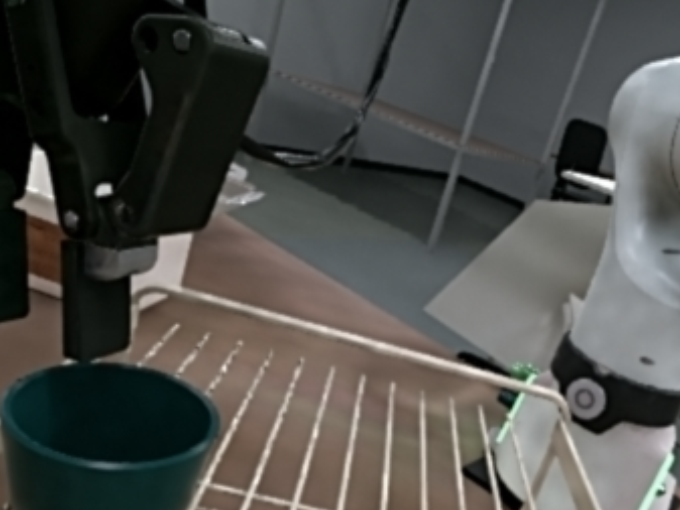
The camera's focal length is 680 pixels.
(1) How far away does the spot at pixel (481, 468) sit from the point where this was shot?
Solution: It's roughly 61.7 centimetres from the lens.
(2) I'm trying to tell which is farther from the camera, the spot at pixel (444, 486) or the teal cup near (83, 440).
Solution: The farther one is the spot at pixel (444, 486).
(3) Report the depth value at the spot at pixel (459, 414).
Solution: Depth: 73.4 centimetres.
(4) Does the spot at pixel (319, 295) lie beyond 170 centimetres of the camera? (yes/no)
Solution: No.
